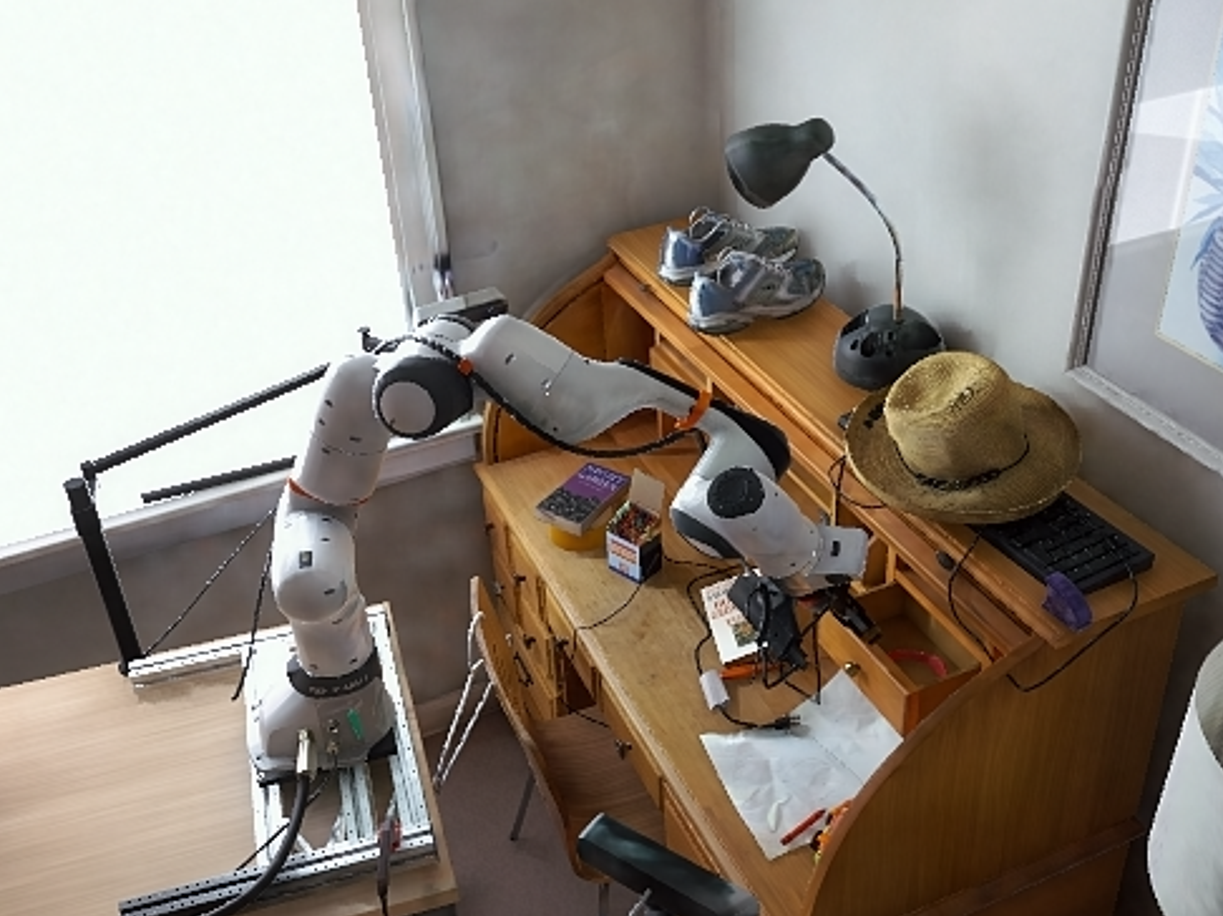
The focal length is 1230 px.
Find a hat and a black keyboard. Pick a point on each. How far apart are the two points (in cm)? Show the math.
Hat: at (995, 431), depth ≈ 152.4 cm
Black keyboard: at (1088, 554), depth ≈ 145.3 cm
Offset across the image ≈ 16.6 cm
Depth offset = 152.4 - 145.3 = 7.1 cm
Total distance = √(offset across the image² + depth offset²) = √(16.6² + 7.1²) = 18.1 cm
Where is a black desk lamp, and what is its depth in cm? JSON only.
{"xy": [897, 330], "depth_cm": 182.2}
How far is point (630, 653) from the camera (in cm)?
200.2
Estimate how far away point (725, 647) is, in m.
1.965
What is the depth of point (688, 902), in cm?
105.8
